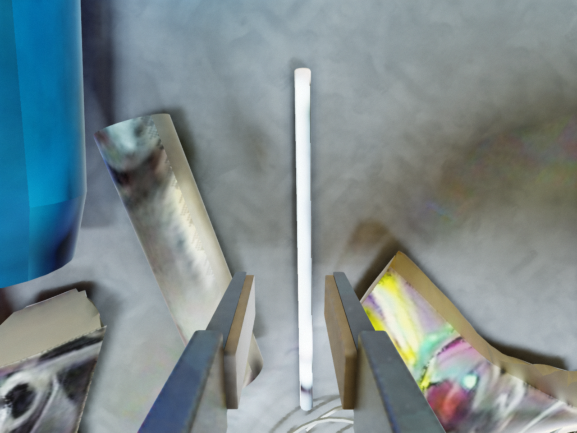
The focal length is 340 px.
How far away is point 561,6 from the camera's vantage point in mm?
167

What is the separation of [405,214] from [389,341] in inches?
4.80

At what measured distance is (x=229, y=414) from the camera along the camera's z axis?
0.219 m

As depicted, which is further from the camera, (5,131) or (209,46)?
(209,46)

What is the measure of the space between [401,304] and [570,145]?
12.4 cm

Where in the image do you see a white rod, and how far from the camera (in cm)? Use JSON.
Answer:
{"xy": [303, 103], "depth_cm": 16.9}

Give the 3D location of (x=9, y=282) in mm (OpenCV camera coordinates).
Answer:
(-104, 25, 127)

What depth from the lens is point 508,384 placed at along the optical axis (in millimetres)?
183

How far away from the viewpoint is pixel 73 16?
0.130 m

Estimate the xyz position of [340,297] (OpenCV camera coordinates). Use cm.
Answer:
(1.7, 2.7, 11.2)

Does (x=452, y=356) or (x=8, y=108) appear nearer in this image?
(x=8, y=108)

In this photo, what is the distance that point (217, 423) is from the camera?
0.255ft

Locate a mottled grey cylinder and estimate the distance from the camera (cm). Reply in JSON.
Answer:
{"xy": [196, 259], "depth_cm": 15.5}

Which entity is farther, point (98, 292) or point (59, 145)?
point (98, 292)

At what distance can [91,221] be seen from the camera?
19.1cm

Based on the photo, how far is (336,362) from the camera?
0.330 feet

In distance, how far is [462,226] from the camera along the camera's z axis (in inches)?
7.53

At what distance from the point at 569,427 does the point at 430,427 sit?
213mm

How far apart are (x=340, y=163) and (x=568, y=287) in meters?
0.153
